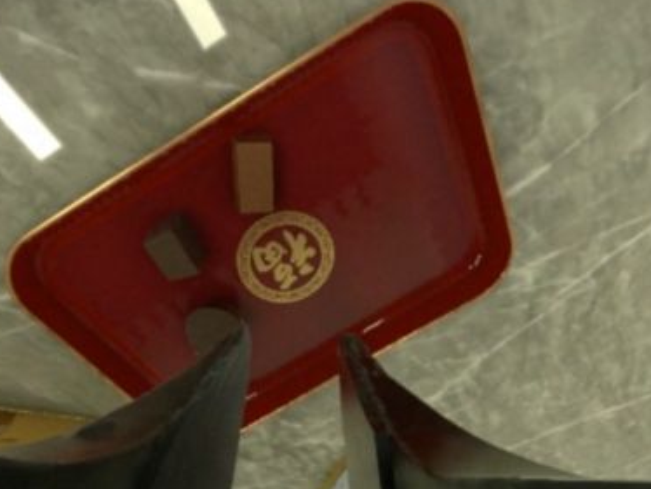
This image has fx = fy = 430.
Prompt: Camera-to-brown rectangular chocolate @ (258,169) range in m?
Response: 0.209 metres

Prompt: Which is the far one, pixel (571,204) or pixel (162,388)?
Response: pixel (571,204)

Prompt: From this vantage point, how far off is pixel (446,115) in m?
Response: 0.238 metres

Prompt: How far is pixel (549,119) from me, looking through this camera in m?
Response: 0.259 metres

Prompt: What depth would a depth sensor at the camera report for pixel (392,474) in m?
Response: 0.066 metres

